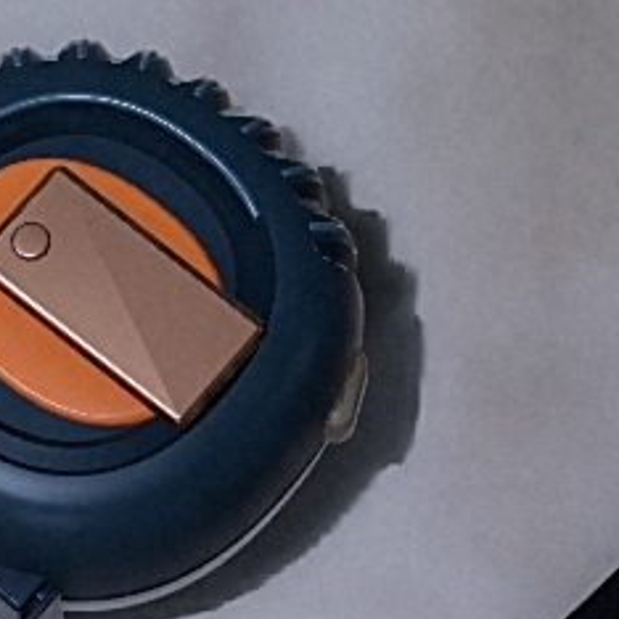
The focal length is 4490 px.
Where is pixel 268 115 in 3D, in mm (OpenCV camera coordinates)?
(-6, -27, 625)

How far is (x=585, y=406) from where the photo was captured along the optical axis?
0.612m

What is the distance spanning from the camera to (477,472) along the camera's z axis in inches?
23.96

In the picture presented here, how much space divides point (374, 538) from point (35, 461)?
57 millimetres

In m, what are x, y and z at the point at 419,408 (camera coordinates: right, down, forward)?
(0.015, 0.013, 0.611)

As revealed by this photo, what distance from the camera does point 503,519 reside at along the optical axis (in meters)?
0.607

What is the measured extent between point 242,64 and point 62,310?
0.067 metres

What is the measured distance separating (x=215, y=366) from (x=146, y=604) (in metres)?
0.045

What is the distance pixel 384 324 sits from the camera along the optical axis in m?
0.615

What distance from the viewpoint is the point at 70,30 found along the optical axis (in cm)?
62.8

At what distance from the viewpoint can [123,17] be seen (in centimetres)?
62.9

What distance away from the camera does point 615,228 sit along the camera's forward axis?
62.0cm

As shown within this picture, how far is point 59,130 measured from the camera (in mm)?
586

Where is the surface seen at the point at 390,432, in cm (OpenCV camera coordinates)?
(1.1, 1.7, 61.0)

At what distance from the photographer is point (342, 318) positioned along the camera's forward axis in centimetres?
58.3
